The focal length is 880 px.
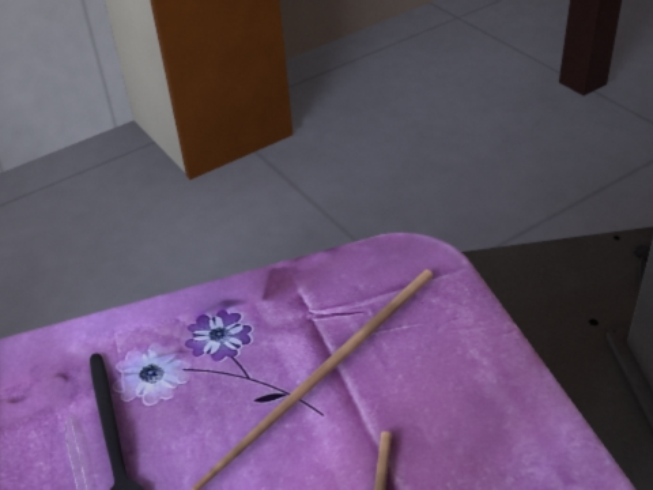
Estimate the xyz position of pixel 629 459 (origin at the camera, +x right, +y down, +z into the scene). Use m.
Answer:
(0.352, 0.250, 1.026)

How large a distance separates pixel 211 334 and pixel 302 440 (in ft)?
0.397

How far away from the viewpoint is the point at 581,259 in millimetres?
1284

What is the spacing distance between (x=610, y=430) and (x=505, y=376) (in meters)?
0.516

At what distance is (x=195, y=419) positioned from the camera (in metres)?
0.593

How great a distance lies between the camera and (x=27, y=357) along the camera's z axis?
64.4 centimetres

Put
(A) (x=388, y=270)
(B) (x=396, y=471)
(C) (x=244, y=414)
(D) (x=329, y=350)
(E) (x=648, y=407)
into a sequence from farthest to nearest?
(E) (x=648, y=407)
(A) (x=388, y=270)
(D) (x=329, y=350)
(C) (x=244, y=414)
(B) (x=396, y=471)

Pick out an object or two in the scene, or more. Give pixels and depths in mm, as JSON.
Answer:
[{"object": "clear plastic spoon", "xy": [83, 478], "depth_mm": 553}, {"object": "chopstick", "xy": [388, 434], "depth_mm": 568}, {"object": "black fork", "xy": [124, 485], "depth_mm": 553}]

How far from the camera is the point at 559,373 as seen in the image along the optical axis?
112.7 cm

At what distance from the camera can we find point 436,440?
22.48 inches

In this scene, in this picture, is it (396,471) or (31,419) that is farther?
(31,419)

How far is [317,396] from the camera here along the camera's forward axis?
0.603m

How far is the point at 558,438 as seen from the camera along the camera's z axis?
1.861 feet

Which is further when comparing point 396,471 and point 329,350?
point 329,350

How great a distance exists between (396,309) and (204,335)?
0.474ft

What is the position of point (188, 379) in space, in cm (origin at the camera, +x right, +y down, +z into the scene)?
(-9.8, 9.5, 62.1)

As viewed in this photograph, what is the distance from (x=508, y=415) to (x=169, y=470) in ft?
0.738

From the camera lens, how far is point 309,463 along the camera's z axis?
0.562 meters
